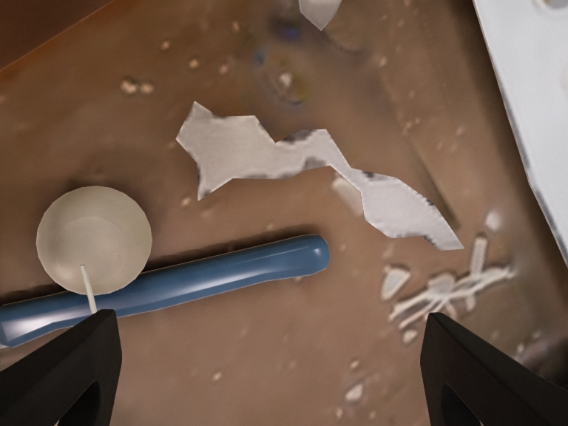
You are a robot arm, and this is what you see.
In this photo, of the scrap @ (217,163) and the cream ball @ (110,228), the one closer to the camera is the cream ball.
From the viewpoint of this photo, the knife @ (302,261) is 20 cm away.
The spot at (419,299) is at a depth of 22 cm.
